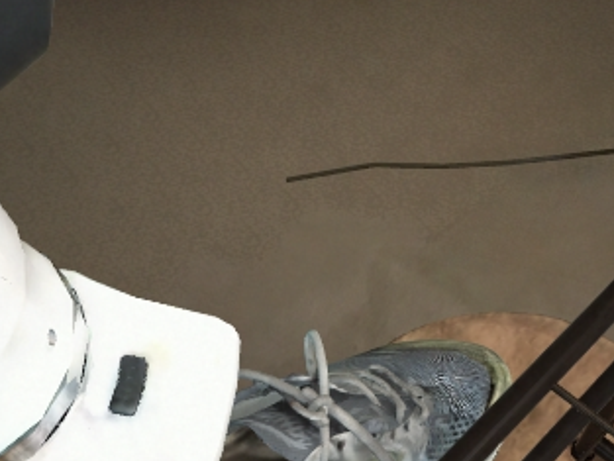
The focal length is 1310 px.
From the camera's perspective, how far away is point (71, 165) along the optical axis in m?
2.062

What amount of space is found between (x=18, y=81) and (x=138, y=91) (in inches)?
7.78

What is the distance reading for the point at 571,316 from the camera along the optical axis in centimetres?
197.1

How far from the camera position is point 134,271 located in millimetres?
1942

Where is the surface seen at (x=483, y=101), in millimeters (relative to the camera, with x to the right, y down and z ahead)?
(304, -223, 2249)

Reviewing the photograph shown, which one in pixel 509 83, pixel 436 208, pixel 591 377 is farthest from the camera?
pixel 509 83

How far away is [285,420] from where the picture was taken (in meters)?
0.622

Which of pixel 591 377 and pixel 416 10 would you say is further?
pixel 416 10

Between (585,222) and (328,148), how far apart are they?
0.432 m

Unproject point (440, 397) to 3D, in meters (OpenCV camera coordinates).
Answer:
(0.073, 0.091, 0.709)

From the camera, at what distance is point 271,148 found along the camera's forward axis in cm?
212.9

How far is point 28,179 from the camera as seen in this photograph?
2.035m

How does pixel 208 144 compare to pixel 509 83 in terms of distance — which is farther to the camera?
pixel 509 83

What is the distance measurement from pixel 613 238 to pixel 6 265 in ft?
5.873

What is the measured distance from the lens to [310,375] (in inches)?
24.72

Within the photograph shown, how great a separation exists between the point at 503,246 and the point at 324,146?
13.28 inches

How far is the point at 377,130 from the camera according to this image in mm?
2179
